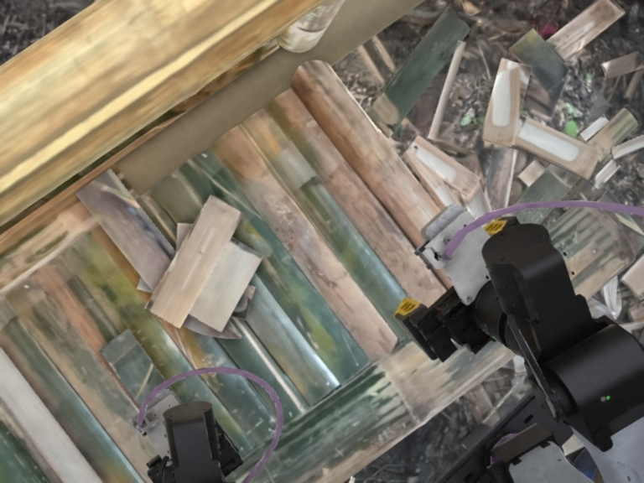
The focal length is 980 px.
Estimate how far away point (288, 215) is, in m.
1.332
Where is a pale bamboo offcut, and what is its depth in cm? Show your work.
Location: (229, 271)
Edges: (204, 323), (248, 246)
Size in pixels = √((248 - 204)² + (323 - 246)²) = 89 px
Real size ≈ 11.9 cm
Distance = focal length × real size / size in pixels = 980 × 11.9 / 89 = 131.0 cm
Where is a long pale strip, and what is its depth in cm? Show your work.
Location: (69, 464)
Edges: (26, 433), (51, 414)
Size in pixels = √((51 - 26)² + (433 - 414)²) = 31 px
Real size ≈ 4.0 cm
Distance = focal length × real size / size in pixels = 980 × 4.0 / 31 = 126.5 cm
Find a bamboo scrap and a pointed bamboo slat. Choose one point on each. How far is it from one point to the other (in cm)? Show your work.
Bamboo scrap: at (133, 377), depth ≈ 128.2 cm
Pointed bamboo slat: at (131, 236), depth ≈ 127.7 cm
Offset in the image plane ≈ 18.4 cm
Depth offset = 128.2 - 127.7 = 0.5 cm
Distance = √(offset in the image plane² + depth offset²) = √(18.4² + 0.5²) = 18.4 cm
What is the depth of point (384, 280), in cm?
134.4
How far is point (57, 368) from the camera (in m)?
1.298
